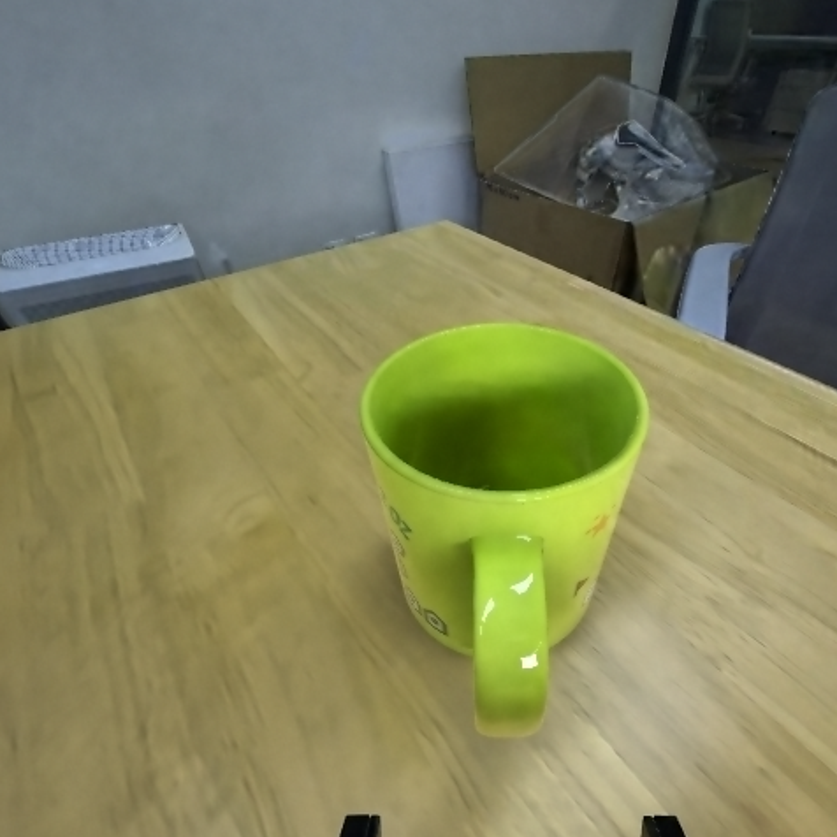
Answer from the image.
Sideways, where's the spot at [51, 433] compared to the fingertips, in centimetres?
Left: 26.2 centimetres.
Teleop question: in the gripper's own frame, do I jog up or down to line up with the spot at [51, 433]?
Up.
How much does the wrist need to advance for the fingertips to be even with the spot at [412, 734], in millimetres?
53 millimetres.
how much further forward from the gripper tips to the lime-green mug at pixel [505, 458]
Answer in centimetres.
12.4 centimetres.
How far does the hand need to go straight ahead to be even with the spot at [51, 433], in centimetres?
18.5 centimetres.
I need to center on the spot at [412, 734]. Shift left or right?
Left.
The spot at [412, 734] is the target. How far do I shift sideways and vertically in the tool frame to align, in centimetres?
Left: 3.0 centimetres, down: 2.4 centimetres.
